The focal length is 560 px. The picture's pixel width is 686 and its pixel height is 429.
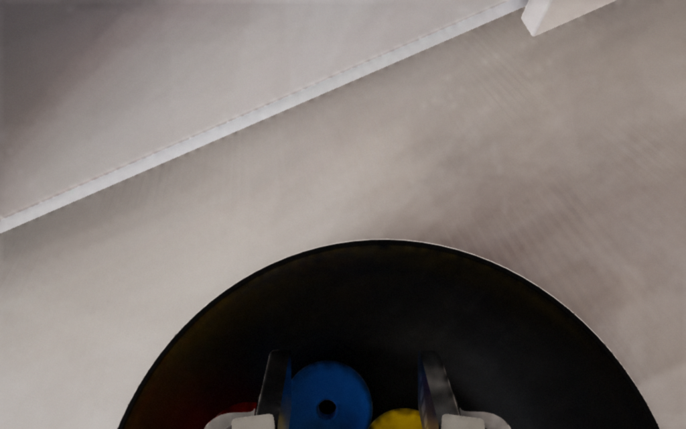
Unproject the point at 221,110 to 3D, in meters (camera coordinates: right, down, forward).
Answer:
(-0.040, -0.034, 0.186)

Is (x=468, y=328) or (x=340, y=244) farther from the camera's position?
(x=468, y=328)

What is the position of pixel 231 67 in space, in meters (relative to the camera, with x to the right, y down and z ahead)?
(-0.038, -0.050, 0.189)

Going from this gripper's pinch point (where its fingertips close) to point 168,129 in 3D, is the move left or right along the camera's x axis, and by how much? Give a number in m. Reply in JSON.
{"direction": "left", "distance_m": 0.061}

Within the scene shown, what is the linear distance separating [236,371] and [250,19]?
13.0 cm

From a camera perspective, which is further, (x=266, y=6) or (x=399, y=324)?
(x=399, y=324)

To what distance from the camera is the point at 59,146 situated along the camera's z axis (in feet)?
0.604

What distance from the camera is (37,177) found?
0.596 feet

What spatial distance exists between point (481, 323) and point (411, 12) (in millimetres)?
116

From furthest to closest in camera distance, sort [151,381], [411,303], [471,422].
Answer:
[411,303], [151,381], [471,422]

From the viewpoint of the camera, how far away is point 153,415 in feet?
0.609

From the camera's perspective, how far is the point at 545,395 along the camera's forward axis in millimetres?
208

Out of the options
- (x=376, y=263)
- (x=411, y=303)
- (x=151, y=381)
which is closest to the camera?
(x=151, y=381)

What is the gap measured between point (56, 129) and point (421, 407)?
14.9cm

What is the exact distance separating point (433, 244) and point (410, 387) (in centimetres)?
7.9

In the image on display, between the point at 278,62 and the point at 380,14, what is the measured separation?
0.039 m

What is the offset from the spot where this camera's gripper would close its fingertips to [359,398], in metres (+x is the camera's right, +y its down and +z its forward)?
(0.003, 0.021, 0.040)

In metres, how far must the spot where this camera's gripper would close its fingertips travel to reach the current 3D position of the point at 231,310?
0.047

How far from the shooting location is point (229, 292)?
0.179 metres

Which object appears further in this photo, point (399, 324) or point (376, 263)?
point (399, 324)

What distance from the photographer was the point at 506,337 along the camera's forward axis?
0.209 m

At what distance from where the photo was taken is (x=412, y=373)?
23.2cm

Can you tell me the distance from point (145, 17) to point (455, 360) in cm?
17.5

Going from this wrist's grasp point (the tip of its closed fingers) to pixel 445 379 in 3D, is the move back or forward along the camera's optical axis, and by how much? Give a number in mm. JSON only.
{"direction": "back", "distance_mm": 21}

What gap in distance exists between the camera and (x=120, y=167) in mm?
182

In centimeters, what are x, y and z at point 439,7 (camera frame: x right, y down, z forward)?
(3.3, -7.1, 19.3)

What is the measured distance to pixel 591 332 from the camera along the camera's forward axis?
6.77 inches
